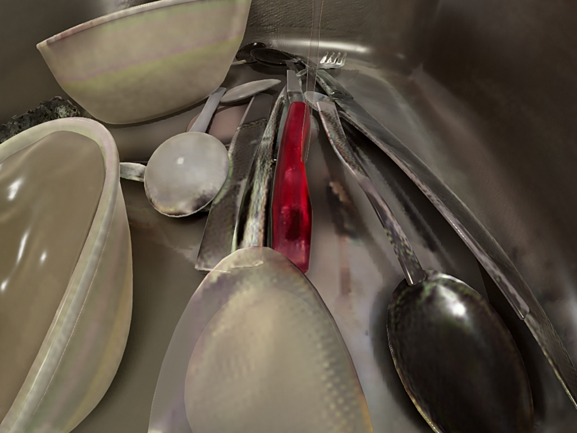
Query: Length of the straight line joining the white spoon at <177, 191> and the thin metal utensil at <483, 258> (cm)?
Result: 10.7 centimetres
Query: Please tell me the depth of the thin metal utensil at <483, 258> as seen from the camera. In cm, please.
Result: 6.9 centimetres
Query: Please determine how far apart the surface at <311, 9> and the surface at <286, 236> are. In cm, please.
Result: 26.4 centimetres
Query: Which one is closer to the lens, the surface at <432, 167> or the white spoon at <177, 191>, in this image?
Result: the white spoon at <177, 191>
